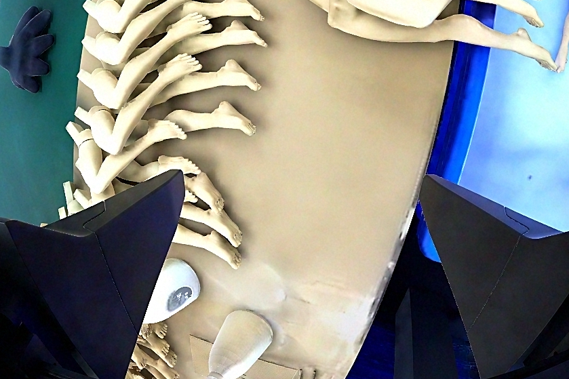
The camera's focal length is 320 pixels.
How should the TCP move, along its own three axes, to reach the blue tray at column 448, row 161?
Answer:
right 4.9 inches, down 1.7 inches and forward 4.5 inches
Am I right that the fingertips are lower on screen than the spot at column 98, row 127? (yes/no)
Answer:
yes
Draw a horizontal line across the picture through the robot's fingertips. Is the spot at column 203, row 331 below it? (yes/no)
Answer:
yes
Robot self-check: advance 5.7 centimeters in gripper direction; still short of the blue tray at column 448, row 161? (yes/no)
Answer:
yes
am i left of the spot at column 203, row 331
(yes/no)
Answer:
no
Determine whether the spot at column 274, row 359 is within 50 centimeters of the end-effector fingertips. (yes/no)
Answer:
yes
